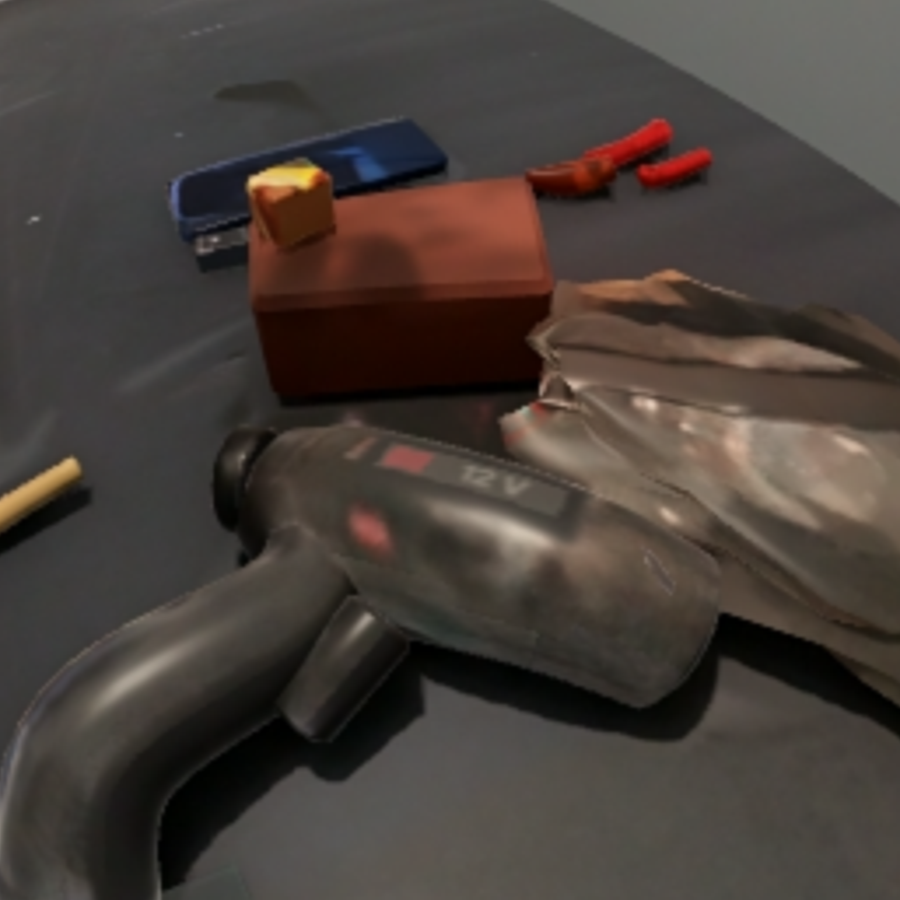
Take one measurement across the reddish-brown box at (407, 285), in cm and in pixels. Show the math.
True size ≈ 11.0 cm
Edges: (249, 296), (553, 276)
Size in pixels = √((553 − 249)² + (296 − 276)²) = 305 px
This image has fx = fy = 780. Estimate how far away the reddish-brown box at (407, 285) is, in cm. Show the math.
Distance from the camera = focal length × true size ÷ size in pixels = 780 × 11.0 ÷ 305 = 28.1 cm
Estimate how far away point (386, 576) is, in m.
0.203
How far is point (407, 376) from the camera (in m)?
0.295
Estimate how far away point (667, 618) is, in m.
0.198
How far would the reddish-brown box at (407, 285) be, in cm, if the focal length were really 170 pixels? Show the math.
Distance from the camera = focal length × true size ÷ size in pixels = 170 × 11.0 ÷ 305 = 6.1 cm
